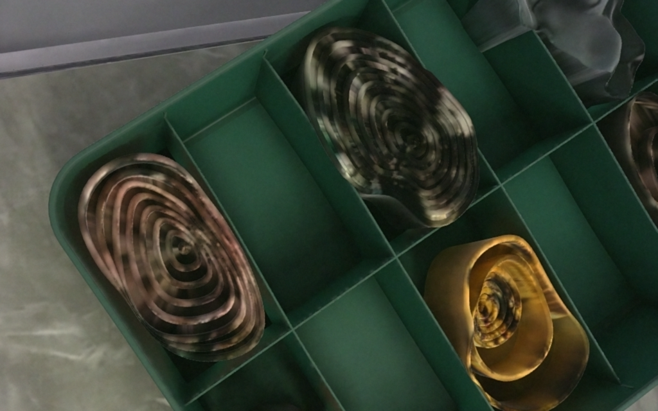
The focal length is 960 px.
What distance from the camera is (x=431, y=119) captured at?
1.494ft

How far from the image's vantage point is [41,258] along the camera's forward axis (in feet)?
1.587

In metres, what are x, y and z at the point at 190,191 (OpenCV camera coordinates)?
(-0.063, -0.006, 0.441)

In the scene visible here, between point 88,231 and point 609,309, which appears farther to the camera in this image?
point 609,309

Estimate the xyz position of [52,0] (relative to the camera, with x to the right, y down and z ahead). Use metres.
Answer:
(-0.151, -0.112, 0.526)

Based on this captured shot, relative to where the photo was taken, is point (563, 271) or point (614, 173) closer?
point (614, 173)

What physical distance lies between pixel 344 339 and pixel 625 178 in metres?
0.164

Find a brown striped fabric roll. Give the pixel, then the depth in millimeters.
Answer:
(184, 289), 444 millimeters

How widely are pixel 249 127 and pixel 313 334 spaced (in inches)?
4.47

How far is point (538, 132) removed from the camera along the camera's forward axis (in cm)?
53.1

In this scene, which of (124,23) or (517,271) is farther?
(124,23)

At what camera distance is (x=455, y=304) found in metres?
0.453

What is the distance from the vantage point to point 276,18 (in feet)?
1.737

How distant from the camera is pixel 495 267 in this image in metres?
0.456

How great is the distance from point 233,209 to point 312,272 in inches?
2.09

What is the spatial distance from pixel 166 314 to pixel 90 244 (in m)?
0.044

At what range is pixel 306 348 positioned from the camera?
50.1cm

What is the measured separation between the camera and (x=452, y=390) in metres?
0.501
